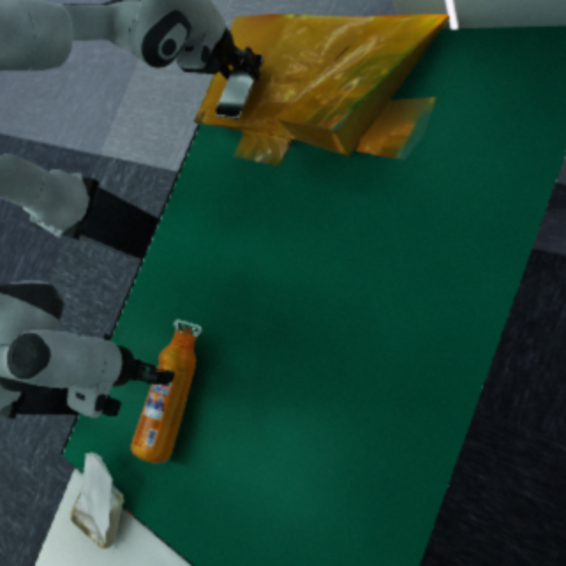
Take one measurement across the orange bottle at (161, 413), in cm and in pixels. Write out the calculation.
Actual size ≈ 27.2 cm
Opposite edges: (147, 461), (187, 333)
Apparent size = √((187 - 147)² + (461 - 333)²) = 134 px
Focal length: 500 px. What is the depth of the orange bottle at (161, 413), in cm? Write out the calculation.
Depth = focal length · actual size / apparent size = 500 · 27.2 / 134 = 101.5 cm
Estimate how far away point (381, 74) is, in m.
0.963
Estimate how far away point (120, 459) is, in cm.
114.5
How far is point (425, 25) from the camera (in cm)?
99.2
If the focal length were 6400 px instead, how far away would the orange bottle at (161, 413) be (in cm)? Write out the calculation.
Depth = focal length · actual size / apparent size = 6400 · 27.2 / 134 = 1299.1 cm
